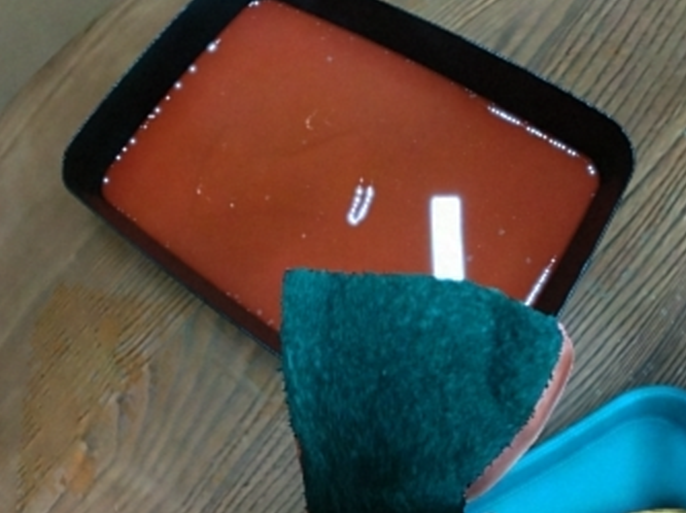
The surface at [450, 237] lies at a distance from the surface at [676, 310] of about 13.4 cm.
The straight-line distance between the surface at [229, 46] and the surface at [586, 56] is 22.9 cm.
The camera depth at the surface at [553, 470] is 22.3 cm.
The direct distance between the surface at [530, 139] and the surface at [553, 470] works out to 17.7 cm.
Of the two, the surface at [676, 310] and the surface at [586, 56], the one nearest the camera is the surface at [676, 310].
For the surface at [229, 46] versus the surface at [530, 139], closer to the camera is the surface at [530, 139].
